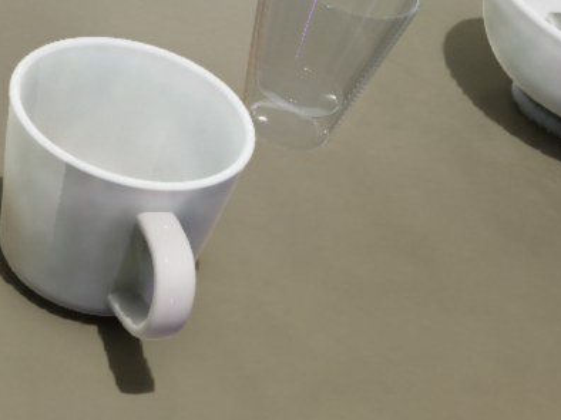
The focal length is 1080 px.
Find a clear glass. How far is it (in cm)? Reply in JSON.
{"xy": [299, 46], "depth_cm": 48.3}
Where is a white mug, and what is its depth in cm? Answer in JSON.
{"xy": [165, 154], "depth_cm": 43.9}
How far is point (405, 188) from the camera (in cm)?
53.6
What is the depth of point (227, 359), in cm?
41.3
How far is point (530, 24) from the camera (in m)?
0.561
